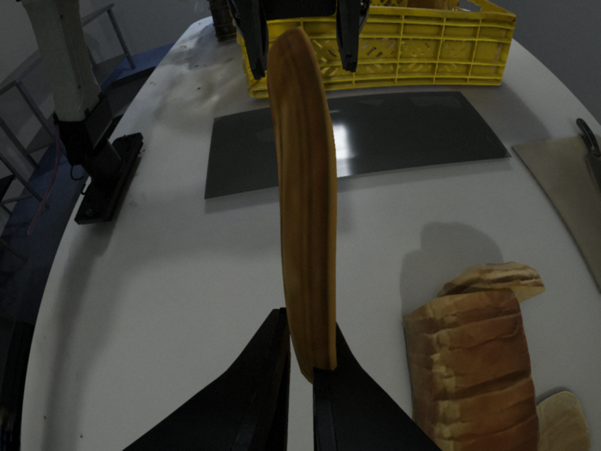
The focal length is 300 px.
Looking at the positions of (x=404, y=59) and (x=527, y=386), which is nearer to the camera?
(x=527, y=386)

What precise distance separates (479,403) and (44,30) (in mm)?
561

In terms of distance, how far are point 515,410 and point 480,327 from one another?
7.9 centimetres

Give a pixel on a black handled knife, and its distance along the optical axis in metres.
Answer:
(594, 149), 0.390 metres

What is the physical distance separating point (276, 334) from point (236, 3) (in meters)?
0.151

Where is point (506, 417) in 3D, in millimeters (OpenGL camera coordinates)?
(160, -149, -157)

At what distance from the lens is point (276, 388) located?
0.190ft

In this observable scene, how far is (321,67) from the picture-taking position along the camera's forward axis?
0.513 m

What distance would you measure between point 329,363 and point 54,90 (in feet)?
1.439

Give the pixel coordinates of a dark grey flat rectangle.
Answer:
(412, 129)

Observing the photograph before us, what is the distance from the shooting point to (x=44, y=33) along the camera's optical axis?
7.74 inches

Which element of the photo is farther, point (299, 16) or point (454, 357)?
point (454, 357)

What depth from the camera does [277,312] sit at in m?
0.090

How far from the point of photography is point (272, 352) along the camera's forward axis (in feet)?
0.214

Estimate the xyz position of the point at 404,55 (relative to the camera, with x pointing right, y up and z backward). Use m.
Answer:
(0.207, 0.338, -0.500)

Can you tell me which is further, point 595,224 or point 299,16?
point 595,224

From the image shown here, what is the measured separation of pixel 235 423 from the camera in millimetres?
41

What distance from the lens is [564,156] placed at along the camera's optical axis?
409 mm

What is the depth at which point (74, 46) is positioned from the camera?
23.5 centimetres
